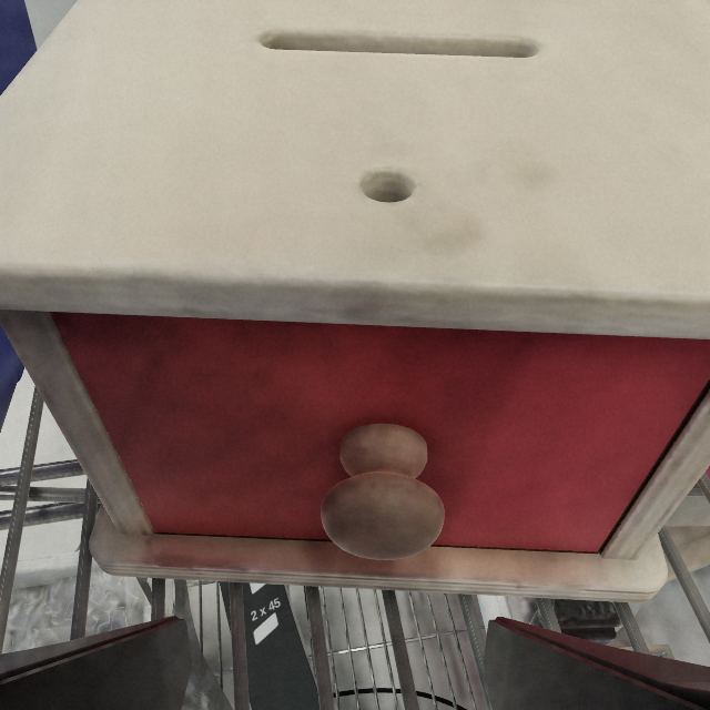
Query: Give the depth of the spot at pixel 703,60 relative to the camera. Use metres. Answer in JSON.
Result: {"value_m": 0.137}
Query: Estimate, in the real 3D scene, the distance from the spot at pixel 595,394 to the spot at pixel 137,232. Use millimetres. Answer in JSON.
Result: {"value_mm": 85}
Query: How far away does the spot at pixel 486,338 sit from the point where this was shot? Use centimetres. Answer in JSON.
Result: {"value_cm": 11.3}
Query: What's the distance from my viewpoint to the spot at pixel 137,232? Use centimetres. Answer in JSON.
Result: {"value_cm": 9.8}
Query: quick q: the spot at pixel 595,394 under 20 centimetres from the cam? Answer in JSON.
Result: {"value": true}
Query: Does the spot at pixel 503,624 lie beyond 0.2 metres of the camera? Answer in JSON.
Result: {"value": false}
